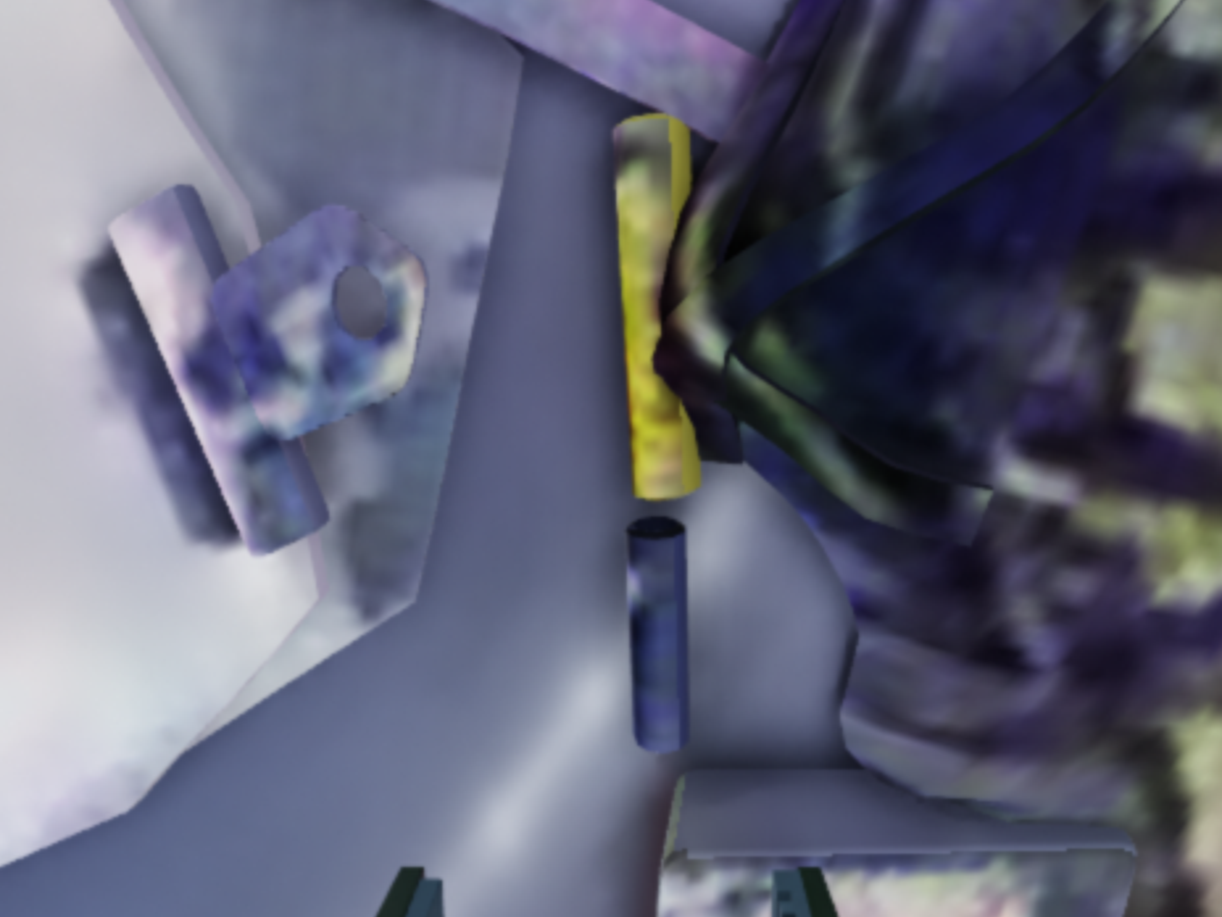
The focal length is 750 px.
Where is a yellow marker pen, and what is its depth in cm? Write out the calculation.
Pixel: (657, 193)
Edge pixels: (650, 113), (668, 500)
Apparent span = sqrt((668 - 650)^2 + (500 - 113)^2) = 387 px
Actual span: about 7.0 cm
Depth = focal length * actual span / apparent span = 750 * 7.0 / 387 = 13.6 cm
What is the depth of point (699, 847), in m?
0.15
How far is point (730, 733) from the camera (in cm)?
16.8
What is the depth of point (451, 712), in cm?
16.6
